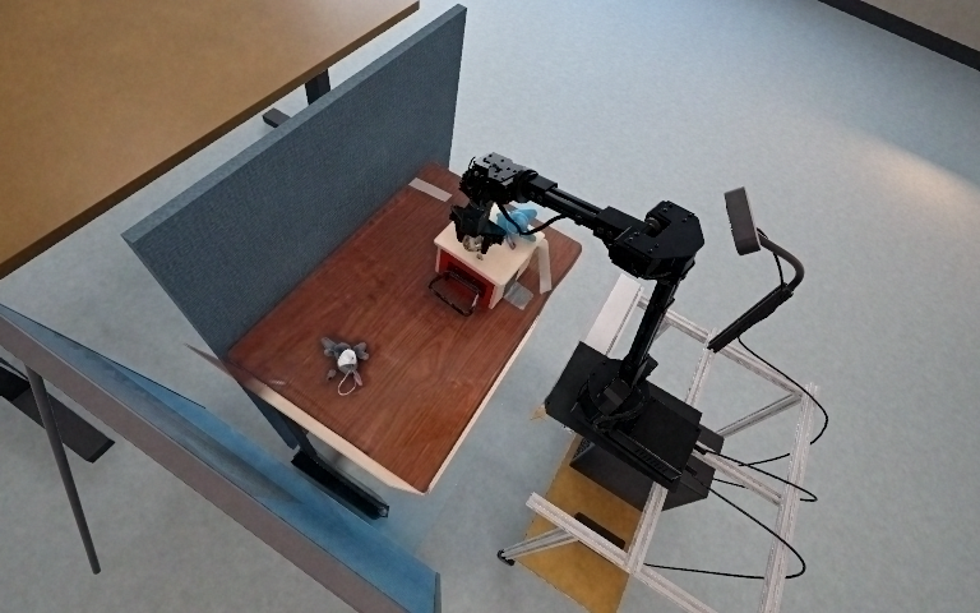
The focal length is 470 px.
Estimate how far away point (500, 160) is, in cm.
64.2
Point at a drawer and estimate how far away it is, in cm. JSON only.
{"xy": [477, 290], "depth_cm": 86.8}
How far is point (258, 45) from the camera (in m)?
1.179
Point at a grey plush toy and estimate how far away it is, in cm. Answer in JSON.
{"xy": [348, 356], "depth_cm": 76.6}
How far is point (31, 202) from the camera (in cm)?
85.4
